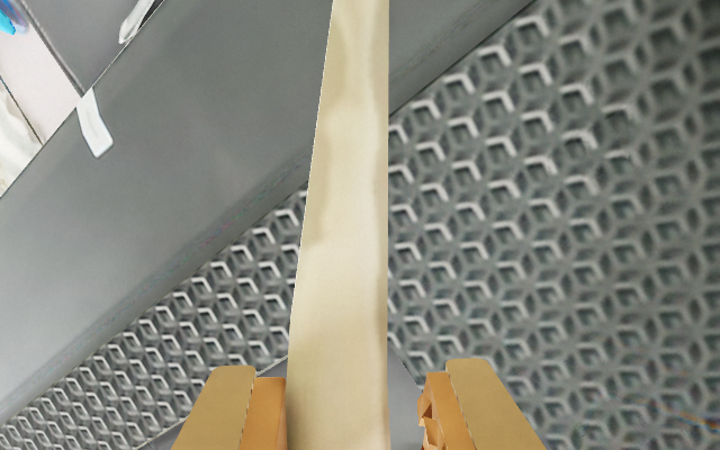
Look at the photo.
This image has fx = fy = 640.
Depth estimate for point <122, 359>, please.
0.194 m
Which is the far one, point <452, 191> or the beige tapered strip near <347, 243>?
point <452, 191>
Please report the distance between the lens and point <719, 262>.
0.118 m
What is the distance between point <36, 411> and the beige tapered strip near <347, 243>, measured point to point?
0.206 m
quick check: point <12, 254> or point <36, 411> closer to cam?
point <36, 411>
